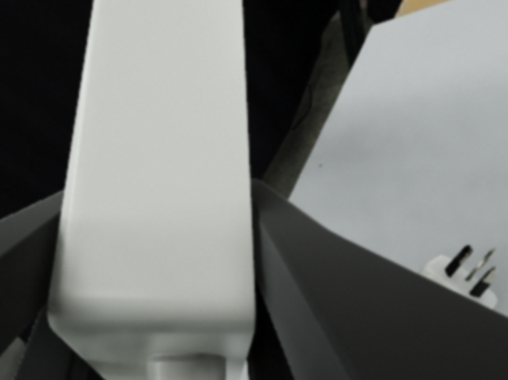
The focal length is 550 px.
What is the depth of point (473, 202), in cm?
35.1
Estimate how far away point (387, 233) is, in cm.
39.1
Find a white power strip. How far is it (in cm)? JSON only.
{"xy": [170, 324], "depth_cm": 6.3}
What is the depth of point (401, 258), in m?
0.368
